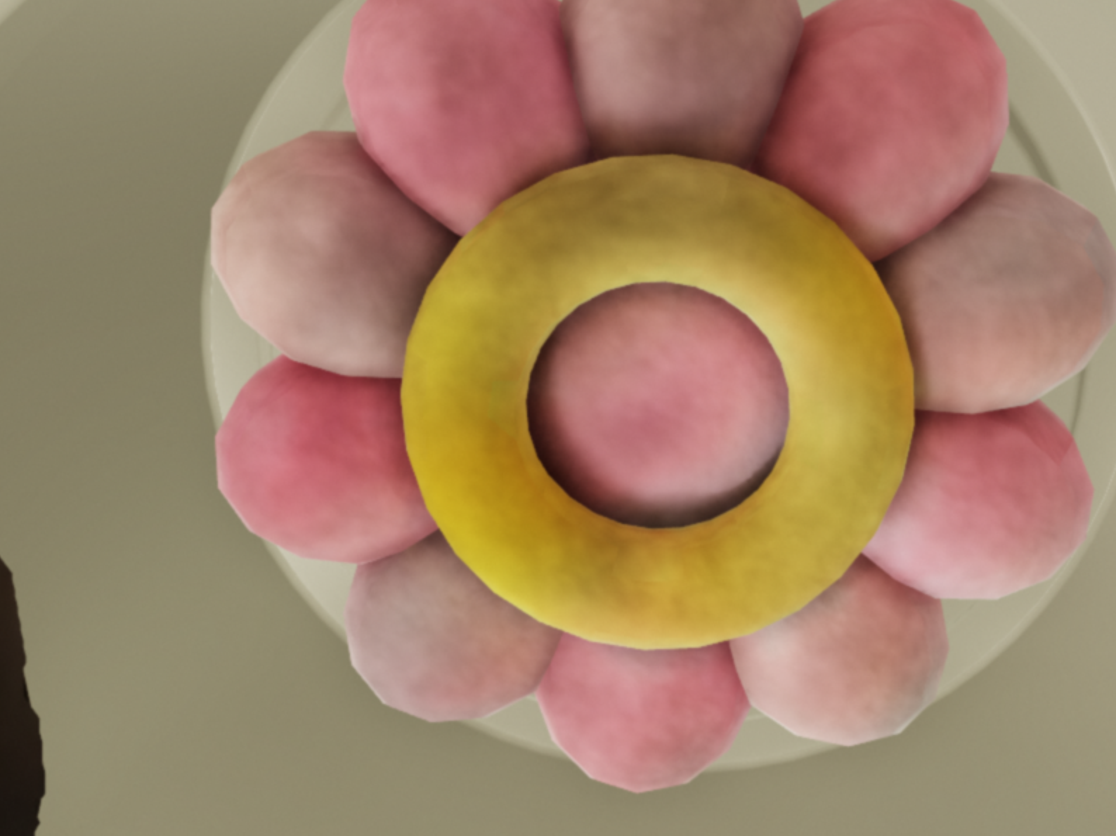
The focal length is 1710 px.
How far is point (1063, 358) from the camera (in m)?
0.124
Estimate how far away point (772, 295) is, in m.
0.116
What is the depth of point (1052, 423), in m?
0.131
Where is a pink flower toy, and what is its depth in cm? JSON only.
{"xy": [806, 342], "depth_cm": 11.7}
